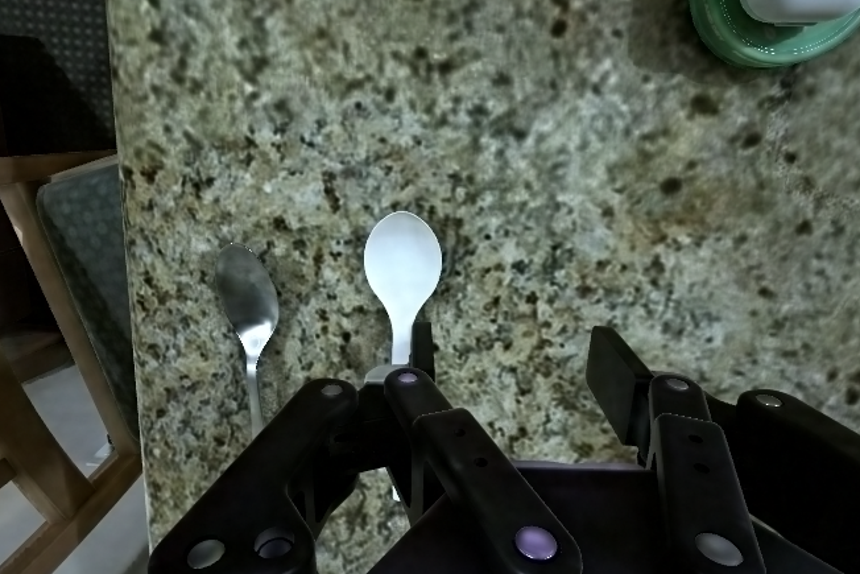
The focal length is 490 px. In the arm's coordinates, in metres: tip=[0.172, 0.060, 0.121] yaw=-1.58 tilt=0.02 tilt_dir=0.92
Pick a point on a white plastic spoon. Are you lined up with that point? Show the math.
White plastic spoon: at (393, 252)
Where the gripper would land: (485, 280)
Offset right in the image ≈ -0.045 m
Offset up in the image ≈ 0.015 m
Image right, in the arm's axes = (cos(yaw), sin(yaw)) = (cos(-1.58), sin(-1.58)) = (-0.009, -1.000)
Image up, in the arm's axes = (-sin(yaw), cos(yaw)) = (1.000, -0.009)
Move = offset right · image right + offset up · image up = -0.045 · (-0.009, -1.000) + 0.015 · (1.000, -0.009) = (0.015, 0.045) m
New position = tip + move = (0.172, 0.060) + (0.015, 0.045) = (0.187, 0.105) m
Length of the move = √(0.015² + 0.045²) = 0.047 m
Lined up (within 0.02 m)? 0.047 ≥ 0.02, so no
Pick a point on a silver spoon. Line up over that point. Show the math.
Silver spoon: at (255, 292)
Where the gripper would land: (485, 280)
Offset right in the image ≈ -0.116 m
Offset up in the image ≈ -0.008 m
Image right, in the arm's axes = (cos(yaw), sin(yaw)) = (cos(-1.58), sin(-1.58)) = (-0.009, -1.000)
Image up, in the arm's axes = (-sin(yaw), cos(yaw)) = (1.000, -0.009)
Move = offset right · image right + offset up · image up = -0.116 · (-0.009, -1.000) + (-0.008) · (1.000, -0.009) = (-0.007, 0.116) m
New position = tip + move = (0.172, 0.060) + (-0.007, 0.116) = (0.165, 0.176) m
Length of the move = √((-0.007)² + 0.116²) = 0.116 m
Lined up to begin with (within 0.02 m)? 0.116 ≥ 0.02, so no
